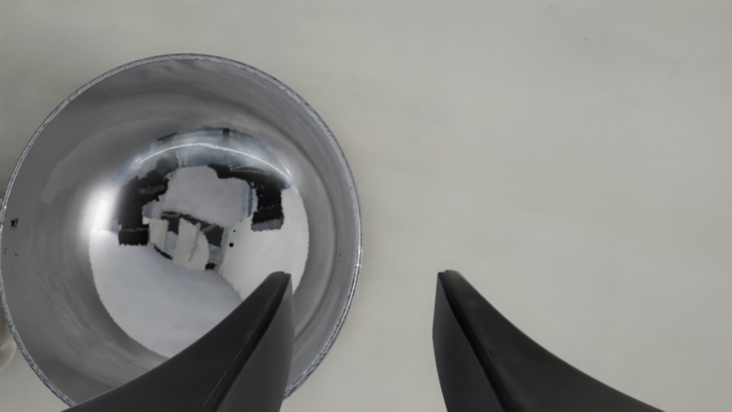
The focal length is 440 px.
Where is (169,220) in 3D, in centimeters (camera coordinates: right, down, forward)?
(-9.6, 0.7, 21.3)

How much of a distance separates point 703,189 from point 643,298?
0.192ft

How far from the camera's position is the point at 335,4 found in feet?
0.770

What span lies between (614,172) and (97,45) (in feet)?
0.931

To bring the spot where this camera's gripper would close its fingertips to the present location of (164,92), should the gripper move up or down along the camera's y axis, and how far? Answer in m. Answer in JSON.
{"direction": "up", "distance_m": 0.074}

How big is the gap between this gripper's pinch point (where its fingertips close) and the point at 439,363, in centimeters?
2.6

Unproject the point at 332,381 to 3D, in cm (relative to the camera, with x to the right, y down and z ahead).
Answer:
(-1.6, 8.5, 21.2)

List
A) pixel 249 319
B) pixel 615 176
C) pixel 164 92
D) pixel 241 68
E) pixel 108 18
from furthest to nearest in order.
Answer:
1. pixel 108 18
2. pixel 615 176
3. pixel 164 92
4. pixel 241 68
5. pixel 249 319

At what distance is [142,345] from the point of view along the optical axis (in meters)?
0.193

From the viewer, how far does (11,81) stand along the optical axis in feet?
0.824

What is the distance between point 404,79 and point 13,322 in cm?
19.6

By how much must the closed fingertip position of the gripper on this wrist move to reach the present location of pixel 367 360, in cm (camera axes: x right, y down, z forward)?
(0.1, 4.9, 9.0)

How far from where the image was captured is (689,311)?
0.198 metres

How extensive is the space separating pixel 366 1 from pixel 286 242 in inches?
5.28

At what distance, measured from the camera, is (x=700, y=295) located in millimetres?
199

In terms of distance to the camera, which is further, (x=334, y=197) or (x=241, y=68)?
(x=334, y=197)

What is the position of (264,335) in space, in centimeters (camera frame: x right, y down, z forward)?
(-2.0, 2.6, 8.8)

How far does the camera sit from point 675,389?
0.195 metres

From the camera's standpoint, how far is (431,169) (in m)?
0.219

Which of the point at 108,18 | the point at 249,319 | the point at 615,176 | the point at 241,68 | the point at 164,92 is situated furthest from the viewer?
the point at 108,18

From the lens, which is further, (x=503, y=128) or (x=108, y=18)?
(x=108, y=18)

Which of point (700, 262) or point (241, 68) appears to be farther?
point (700, 262)

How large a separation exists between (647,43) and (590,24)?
0.093 ft

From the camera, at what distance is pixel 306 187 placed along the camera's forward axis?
20.1 centimetres

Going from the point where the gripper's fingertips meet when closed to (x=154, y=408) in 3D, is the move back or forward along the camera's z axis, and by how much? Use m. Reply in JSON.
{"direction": "back", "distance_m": 0.060}

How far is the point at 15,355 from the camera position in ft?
0.760

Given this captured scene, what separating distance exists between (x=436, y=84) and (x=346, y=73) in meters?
0.047
